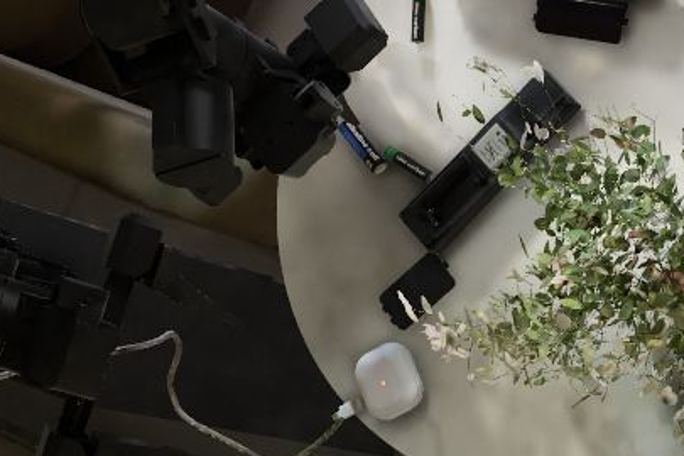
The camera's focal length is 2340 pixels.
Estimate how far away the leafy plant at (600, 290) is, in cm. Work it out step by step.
True size ~ 16.9 cm
Opposite edges: (569, 378), (655, 138)
Size in pixels = sqrt((655 - 569)**2 + (378 - 138)**2) = 255 px
Depth = focal length * true size / size in pixels = 2340 * 16.9 / 255 = 155.1 cm
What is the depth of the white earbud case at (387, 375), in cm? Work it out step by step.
True size ~ 5.3 cm
Opposite edges: (376, 348), (402, 413)
Size in pixels = sqrt((402 - 376)**2 + (413 - 348)**2) = 70 px
Depth = focal length * true size / size in pixels = 2340 * 5.3 / 70 = 177.2 cm
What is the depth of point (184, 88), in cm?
160.6
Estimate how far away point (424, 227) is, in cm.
176.2
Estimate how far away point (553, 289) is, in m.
1.57
